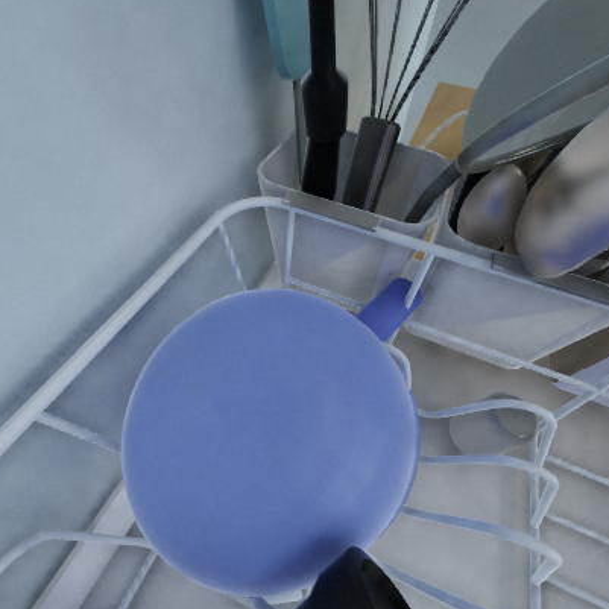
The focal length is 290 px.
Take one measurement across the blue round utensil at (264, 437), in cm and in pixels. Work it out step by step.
Real size ≈ 10.2 cm
Edges: (121, 437), (420, 437)
Apparent size = 420 − 121 = 299 px
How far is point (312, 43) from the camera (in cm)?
9.5
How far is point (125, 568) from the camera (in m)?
0.151
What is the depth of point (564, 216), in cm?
9.5
